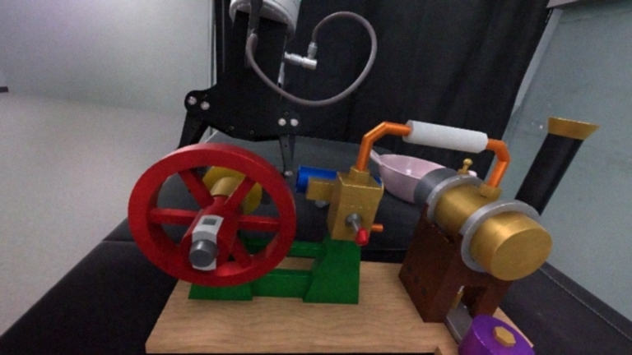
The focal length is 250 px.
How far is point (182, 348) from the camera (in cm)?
17.2
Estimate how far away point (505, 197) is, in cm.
76.1
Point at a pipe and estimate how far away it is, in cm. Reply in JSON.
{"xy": [426, 134], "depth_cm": 17.5}
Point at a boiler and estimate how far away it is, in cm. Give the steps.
Location: (507, 238)
Opposite edges: (484, 221), (536, 269)
Size in pixels = √((536 − 484)² + (269 − 221)²) = 71 px
Actual size ≈ 5.2 cm
Depth = focal length × actual size / size in pixels = 250 × 5.2 / 71 = 18.3 cm
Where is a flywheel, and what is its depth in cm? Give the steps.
Location: (220, 219)
Opposite edges: (127, 214), (295, 214)
Size in pixels = 295 − 127 = 168 px
Actual size ≈ 9.8 cm
Depth = focal length × actual size / size in pixels = 250 × 9.8 / 168 = 14.6 cm
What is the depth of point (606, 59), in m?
0.562
